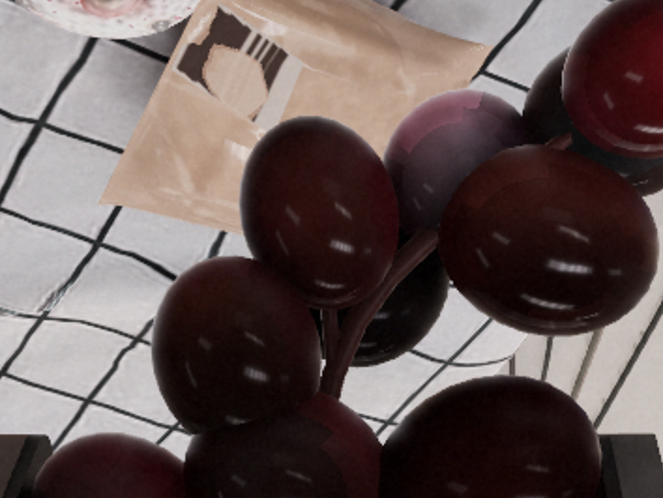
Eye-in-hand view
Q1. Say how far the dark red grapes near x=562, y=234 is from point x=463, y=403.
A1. 0.020 meters

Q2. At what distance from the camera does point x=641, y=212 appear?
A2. 0.180 meters

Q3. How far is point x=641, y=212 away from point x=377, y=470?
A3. 0.039 meters

